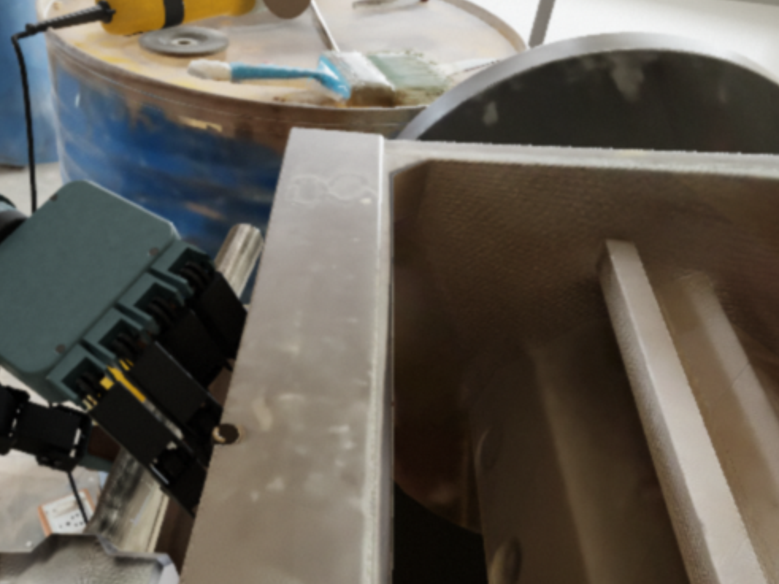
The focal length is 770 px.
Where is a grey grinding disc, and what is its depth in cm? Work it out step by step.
Position in the image: (203, 43)
Edges: (138, 42), (229, 42)
Apparent size = 229 - 138 = 91 px
Physical size ≈ 10.4 cm
Depth = focal length · physical size / apparent size = 770 · 10.4 / 91 = 88.0 cm
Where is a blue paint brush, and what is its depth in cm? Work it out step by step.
Position in the image: (421, 78)
Edges: (230, 81), (450, 76)
Apparent size = √((450 - 230)² + (81 - 76)²) = 220 px
Physical size ≈ 23.8 cm
Depth = focal length · physical size / apparent size = 770 · 23.8 / 220 = 83.3 cm
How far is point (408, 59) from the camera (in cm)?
84.3
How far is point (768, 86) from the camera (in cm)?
60.3
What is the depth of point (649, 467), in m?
0.474
